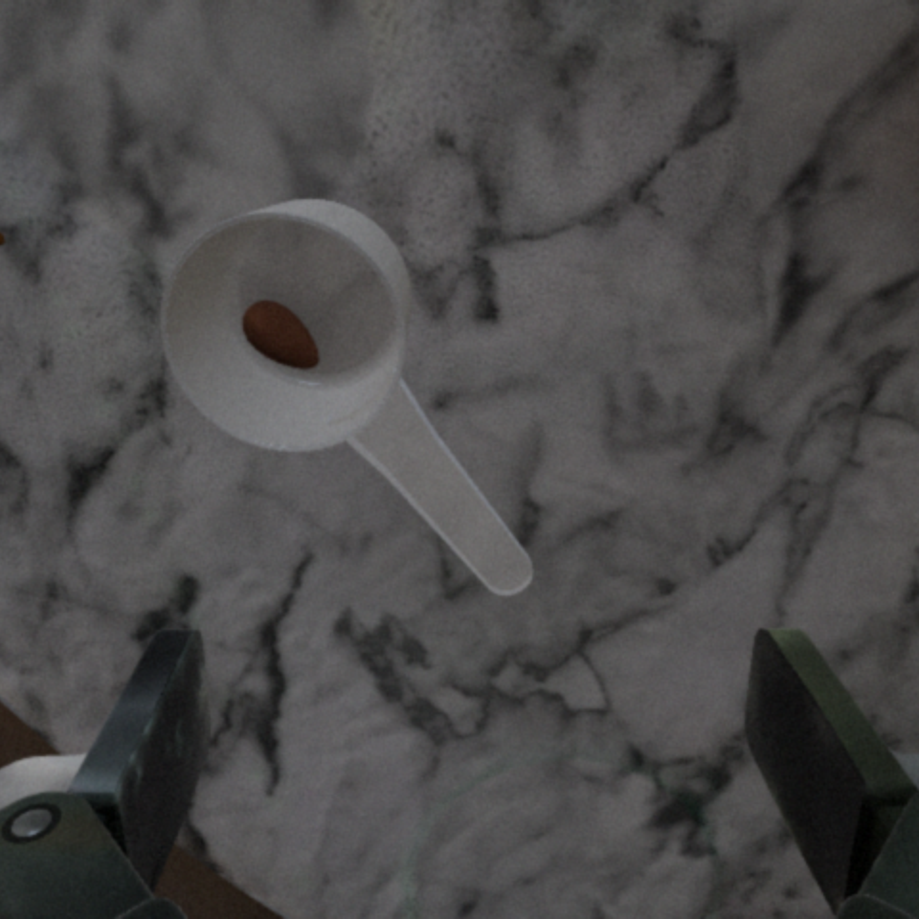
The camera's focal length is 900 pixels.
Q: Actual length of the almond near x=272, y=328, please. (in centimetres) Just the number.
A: 2.0
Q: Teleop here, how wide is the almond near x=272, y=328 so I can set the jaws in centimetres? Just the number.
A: 1.2
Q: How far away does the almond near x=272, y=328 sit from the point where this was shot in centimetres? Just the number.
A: 21.0
